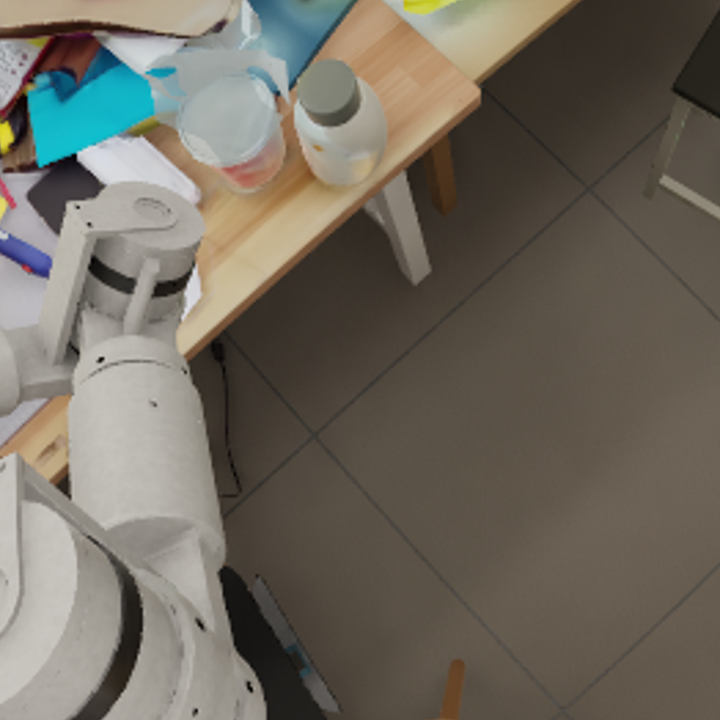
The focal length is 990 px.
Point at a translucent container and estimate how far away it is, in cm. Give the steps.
Position in the image: (240, 122)
Endpoints: (215, 50), (215, 170)
Size in the image = 170 − 50 = 120 px
Physical size ≈ 11.7 cm
Distance from the camera = focal length × physical size ÷ size in the image = 990 × 11.7 ÷ 120 = 96.5 cm
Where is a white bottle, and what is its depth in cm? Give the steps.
Position in the image: (325, 103)
Endpoints: (297, 134), (381, 109)
Size in the image = √((381 − 297)² + (134 − 109)²) = 88 px
Physical size ≈ 8.5 cm
Distance from the camera = focal length × physical size ÷ size in the image = 990 × 8.5 ÷ 88 = 95.6 cm
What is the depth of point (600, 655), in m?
1.603
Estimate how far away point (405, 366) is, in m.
1.731
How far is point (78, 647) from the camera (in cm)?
36.9
